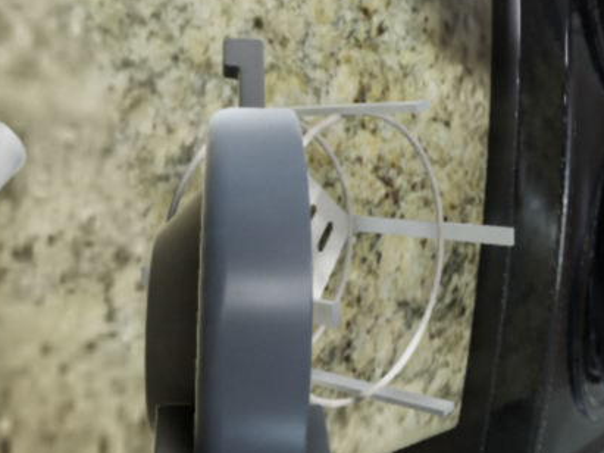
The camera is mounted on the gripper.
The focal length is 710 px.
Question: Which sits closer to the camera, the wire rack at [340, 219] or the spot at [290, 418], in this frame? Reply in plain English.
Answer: Between the wire rack at [340, 219] and the spot at [290, 418], the one more in the foreground is the spot at [290, 418].

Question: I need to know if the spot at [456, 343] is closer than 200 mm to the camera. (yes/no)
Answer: no

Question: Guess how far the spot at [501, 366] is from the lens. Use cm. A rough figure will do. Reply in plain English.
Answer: Measured from the camera, the spot at [501, 366] is 47 cm away.

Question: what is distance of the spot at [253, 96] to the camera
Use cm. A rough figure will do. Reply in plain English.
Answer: The distance from the camera to the spot at [253, 96] is 16 cm.

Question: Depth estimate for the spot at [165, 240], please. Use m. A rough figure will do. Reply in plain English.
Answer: The spot at [165, 240] lies at roughly 0.12 m from the camera.

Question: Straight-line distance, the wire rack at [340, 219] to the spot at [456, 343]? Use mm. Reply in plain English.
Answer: The 3D distance between the wire rack at [340, 219] and the spot at [456, 343] comes to 174 mm.

